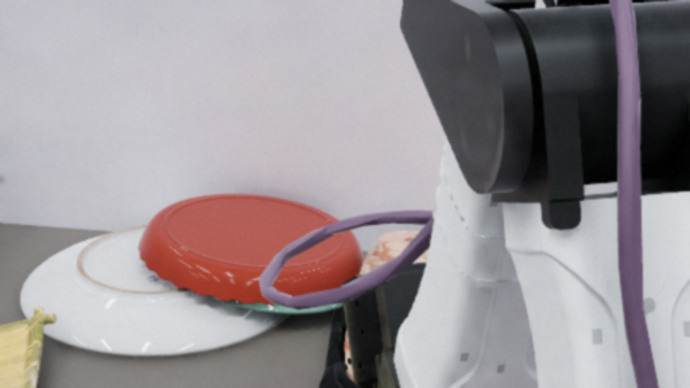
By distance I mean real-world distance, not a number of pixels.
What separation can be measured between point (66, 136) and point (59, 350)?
0.784ft

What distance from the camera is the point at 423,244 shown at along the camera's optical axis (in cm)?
76.9

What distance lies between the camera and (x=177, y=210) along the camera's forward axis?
133.4 centimetres

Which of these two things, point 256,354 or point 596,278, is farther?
point 256,354

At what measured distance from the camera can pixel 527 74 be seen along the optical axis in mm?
563

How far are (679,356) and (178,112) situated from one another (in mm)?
849

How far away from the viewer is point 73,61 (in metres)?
1.386

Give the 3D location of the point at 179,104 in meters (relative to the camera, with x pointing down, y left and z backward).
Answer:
(-0.072, 0.132, -1.382)

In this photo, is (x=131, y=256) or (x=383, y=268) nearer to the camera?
(x=383, y=268)

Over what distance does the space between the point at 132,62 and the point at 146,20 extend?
3.8 cm

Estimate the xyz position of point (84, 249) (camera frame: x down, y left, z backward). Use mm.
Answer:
(43, 200, -1325)

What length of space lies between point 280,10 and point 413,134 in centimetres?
14.1

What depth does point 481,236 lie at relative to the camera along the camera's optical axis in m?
0.685

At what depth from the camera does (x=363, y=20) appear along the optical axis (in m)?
1.326

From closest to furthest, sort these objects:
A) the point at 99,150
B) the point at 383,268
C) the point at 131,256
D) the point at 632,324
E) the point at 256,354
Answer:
1. the point at 632,324
2. the point at 383,268
3. the point at 256,354
4. the point at 131,256
5. the point at 99,150

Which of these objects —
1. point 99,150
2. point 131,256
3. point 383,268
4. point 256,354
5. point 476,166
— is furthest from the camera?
point 99,150

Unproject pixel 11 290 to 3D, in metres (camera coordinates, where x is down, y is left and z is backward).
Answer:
(0.074, 0.257, -1.329)

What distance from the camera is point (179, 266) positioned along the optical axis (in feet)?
4.117

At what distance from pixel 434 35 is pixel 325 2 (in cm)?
70.2

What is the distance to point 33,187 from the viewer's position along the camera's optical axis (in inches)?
56.56

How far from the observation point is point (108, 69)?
4.537 ft

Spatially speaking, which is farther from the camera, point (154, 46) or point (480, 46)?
point (154, 46)

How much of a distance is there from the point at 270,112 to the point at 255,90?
2.1 cm
